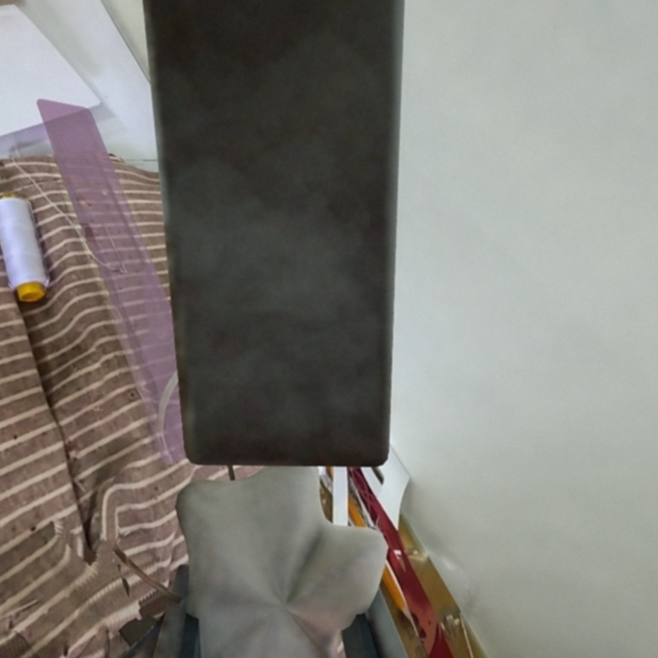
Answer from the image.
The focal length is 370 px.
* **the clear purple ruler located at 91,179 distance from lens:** 8.4 inches.
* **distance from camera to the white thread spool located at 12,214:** 6.6 inches.
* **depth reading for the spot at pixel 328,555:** 3.5 inches.
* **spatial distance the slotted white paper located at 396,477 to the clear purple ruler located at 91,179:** 12.7 inches.
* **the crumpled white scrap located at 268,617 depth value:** 3.4 inches.
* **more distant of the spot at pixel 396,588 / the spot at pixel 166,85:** The spot at pixel 396,588.
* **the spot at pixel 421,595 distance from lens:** 13.5 inches.
